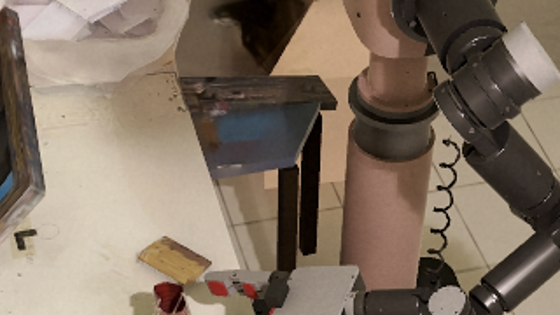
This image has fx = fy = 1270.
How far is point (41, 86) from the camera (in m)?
2.45
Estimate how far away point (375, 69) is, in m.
2.13
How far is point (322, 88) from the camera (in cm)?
295.3
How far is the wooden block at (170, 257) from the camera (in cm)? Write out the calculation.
True size ≈ 10.8 cm
Endpoints: (148, 245), (201, 275)
Size in pixels = √((201 − 148)² + (275 − 245)²) = 61 px
Distance = focal length × true size / size in pixels = 1270 × 10.8 / 61 = 224.9 cm
